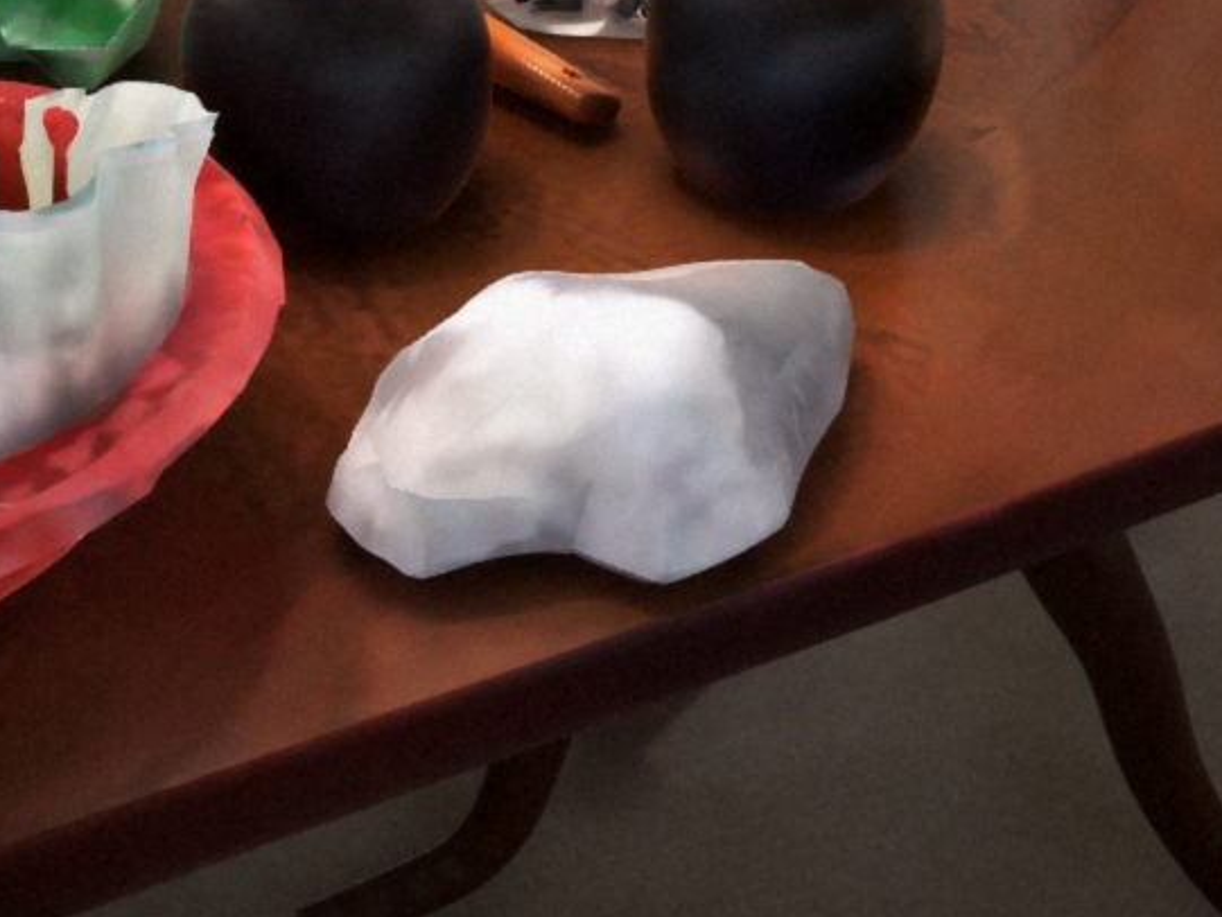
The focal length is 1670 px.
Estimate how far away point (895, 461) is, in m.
0.31
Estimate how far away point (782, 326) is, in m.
0.29
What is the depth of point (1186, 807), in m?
1.07
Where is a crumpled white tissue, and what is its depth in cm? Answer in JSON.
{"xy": [651, 450], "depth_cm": 26.7}
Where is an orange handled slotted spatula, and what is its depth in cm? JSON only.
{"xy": [531, 62], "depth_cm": 40.4}
